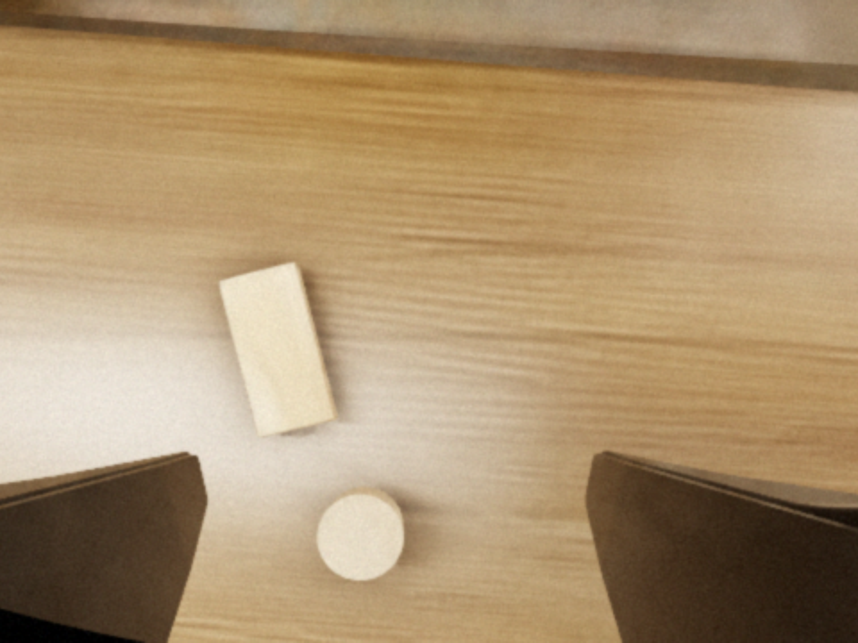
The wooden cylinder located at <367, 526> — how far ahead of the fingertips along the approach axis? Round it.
3in
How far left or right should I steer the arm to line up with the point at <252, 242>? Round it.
Left by 2in
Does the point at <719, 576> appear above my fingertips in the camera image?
No
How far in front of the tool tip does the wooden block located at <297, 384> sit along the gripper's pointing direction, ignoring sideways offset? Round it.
5in
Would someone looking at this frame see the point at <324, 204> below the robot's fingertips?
No
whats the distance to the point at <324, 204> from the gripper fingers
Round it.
8in
